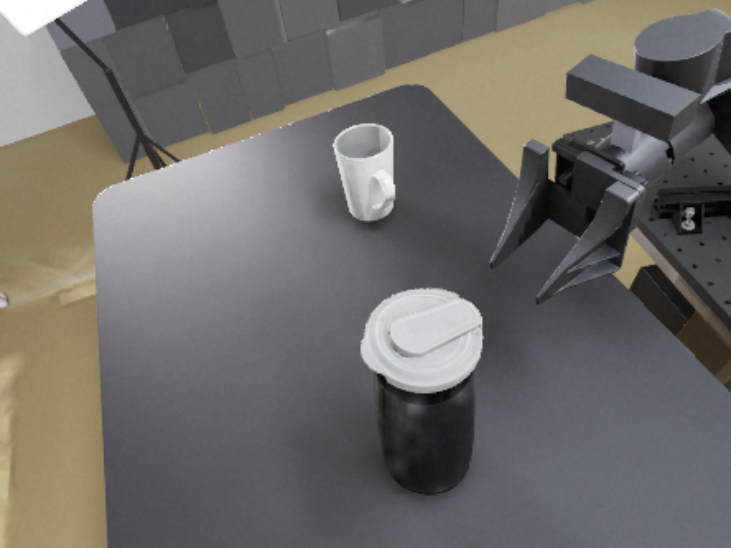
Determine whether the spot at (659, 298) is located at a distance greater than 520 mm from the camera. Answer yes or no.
yes

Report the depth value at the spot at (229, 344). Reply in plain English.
677 mm.

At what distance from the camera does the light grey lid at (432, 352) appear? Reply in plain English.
370 mm, roughly.

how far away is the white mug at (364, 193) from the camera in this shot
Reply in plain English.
754 mm or so.

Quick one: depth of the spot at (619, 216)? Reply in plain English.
Looks like 417 mm.

